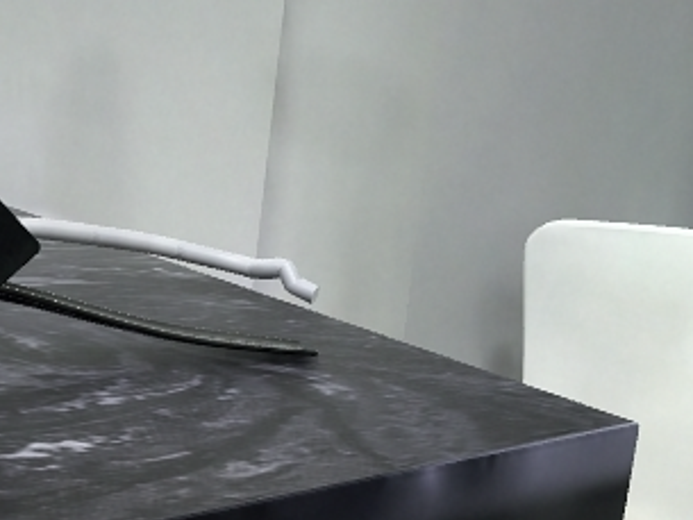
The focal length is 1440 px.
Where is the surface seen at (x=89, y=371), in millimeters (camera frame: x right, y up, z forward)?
(-82, -36, 464)

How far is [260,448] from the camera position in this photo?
40.5 centimetres

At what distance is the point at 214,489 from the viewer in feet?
1.208

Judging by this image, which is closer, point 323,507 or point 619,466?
point 323,507

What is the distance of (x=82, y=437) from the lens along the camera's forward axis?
1.305ft

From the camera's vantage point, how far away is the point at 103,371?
46.6cm

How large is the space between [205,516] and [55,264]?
29.0cm

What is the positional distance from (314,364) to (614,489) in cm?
11.3

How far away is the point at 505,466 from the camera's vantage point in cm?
43.2

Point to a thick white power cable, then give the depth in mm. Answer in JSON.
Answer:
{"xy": [39, 228], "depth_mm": 579}

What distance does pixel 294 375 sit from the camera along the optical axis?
48.7 centimetres

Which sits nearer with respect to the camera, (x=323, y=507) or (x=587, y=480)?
(x=323, y=507)

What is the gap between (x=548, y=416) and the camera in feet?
1.552

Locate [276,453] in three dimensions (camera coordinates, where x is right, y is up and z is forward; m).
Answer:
(-0.020, -0.054, 0.403)

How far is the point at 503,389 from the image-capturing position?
1.645 ft

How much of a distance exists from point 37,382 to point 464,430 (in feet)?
0.434

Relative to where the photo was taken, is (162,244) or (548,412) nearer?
(548,412)
